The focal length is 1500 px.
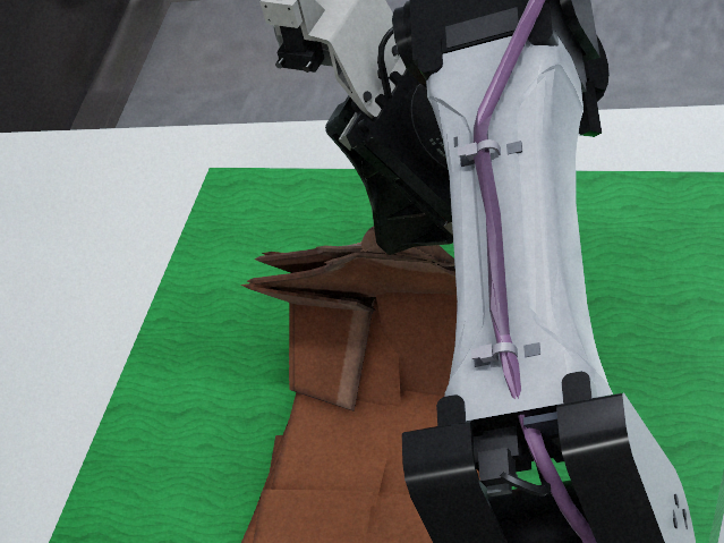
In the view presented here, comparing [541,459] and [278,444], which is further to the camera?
[278,444]

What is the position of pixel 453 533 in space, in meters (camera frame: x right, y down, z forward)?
(0.037, 0.105, 0.600)

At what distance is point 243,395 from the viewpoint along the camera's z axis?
1114 mm

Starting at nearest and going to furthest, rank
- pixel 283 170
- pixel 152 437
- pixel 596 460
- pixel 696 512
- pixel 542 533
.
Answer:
pixel 596 460 < pixel 542 533 < pixel 696 512 < pixel 152 437 < pixel 283 170

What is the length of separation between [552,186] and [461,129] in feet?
0.17

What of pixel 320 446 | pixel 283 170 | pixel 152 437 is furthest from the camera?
pixel 283 170

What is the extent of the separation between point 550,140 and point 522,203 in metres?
0.04

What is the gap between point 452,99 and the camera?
2.172 ft

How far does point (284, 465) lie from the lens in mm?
1037

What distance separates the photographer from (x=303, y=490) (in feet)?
3.34

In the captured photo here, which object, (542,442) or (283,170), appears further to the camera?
(283,170)

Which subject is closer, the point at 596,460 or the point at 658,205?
the point at 596,460

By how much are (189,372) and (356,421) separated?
17.9cm

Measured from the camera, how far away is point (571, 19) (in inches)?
27.01

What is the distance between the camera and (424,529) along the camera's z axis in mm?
967

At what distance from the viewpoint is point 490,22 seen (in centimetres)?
67.1

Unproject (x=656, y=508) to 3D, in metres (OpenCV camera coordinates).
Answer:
(0.115, 0.092, 0.584)

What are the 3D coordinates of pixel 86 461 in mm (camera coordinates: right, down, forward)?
(-209, 145, 1137)

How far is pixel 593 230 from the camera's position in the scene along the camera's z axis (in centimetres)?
107.3

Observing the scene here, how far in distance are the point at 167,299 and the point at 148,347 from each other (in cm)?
4.4

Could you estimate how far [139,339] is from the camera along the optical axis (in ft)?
3.90

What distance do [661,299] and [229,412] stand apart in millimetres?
327

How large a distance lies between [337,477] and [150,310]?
0.875 feet
